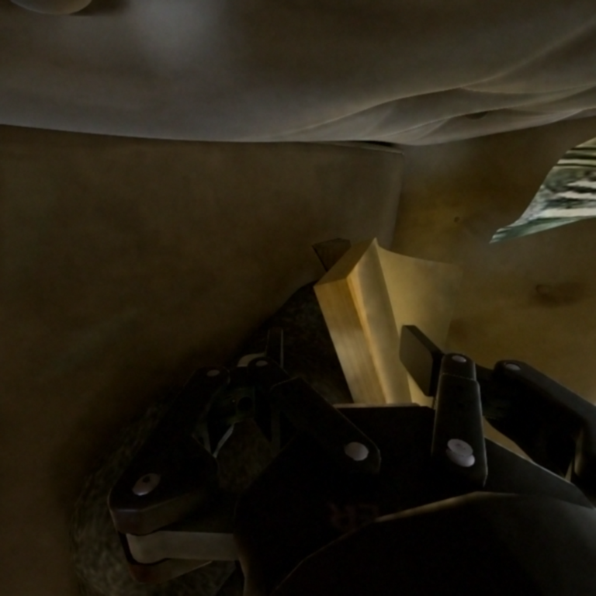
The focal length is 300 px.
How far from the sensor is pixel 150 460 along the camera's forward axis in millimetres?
75

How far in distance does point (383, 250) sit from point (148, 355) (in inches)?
6.96

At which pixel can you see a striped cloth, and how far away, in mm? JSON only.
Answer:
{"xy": [573, 199], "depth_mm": 147}

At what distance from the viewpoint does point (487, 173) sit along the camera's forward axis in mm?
368

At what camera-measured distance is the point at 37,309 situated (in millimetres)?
135

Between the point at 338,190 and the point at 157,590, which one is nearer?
the point at 157,590

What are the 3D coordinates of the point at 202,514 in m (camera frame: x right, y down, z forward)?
(-0.023, 0.052, 0.071)

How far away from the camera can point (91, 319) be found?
0.498 feet

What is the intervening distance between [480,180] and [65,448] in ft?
1.565

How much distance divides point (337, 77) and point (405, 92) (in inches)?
1.51

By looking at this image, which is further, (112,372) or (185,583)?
(112,372)

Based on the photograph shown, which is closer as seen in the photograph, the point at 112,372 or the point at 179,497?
the point at 179,497

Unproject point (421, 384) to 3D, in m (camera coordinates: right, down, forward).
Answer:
(0.059, 0.041, 0.141)

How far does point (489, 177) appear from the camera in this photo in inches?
14.51

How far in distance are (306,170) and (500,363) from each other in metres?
0.205

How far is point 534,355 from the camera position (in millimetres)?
394

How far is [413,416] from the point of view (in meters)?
0.093

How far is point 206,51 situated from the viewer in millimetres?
80
